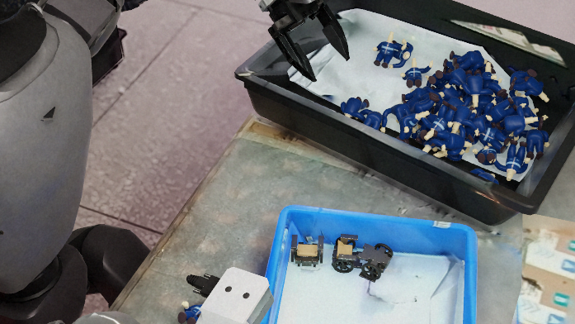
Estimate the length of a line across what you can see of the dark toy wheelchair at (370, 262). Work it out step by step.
True size ≈ 4.9 cm
Edge pixels: (362, 277), (382, 243)
Apparent size = √((382 - 362)² + (277 - 243)²) = 39 px
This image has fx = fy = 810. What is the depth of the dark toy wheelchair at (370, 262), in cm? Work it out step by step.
Distance = focal length × true size / apparent size = 810 × 4.9 / 39 = 101.8 cm
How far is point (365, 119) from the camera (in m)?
1.197
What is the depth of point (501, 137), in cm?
114.9
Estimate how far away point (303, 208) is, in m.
1.023
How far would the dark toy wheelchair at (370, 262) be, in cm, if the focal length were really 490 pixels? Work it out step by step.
Distance = focal length × true size / apparent size = 490 × 4.9 / 39 = 61.6 cm
